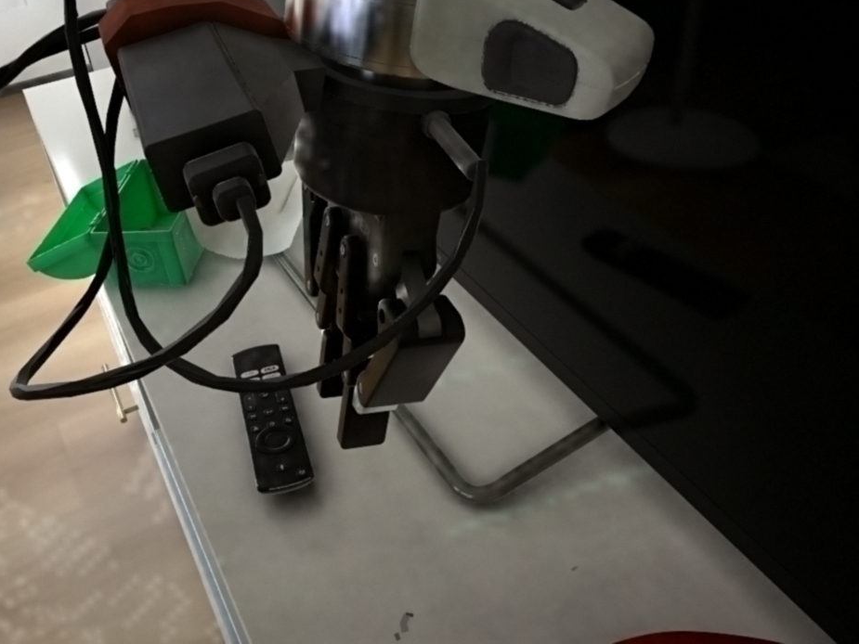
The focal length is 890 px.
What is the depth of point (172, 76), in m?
0.276
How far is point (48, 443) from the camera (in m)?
1.565
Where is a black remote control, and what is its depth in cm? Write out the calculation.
Pixel: (276, 470)
Edge pixels: (248, 445), (303, 434)
Apparent size = sqrt((303 - 248)^2 + (445 - 434)^2) = 56 px
Physical size: about 3.9 cm
Distance from the camera = focal length * physical size / apparent size = 890 * 3.9 / 56 = 62.0 cm
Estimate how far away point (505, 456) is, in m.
0.619
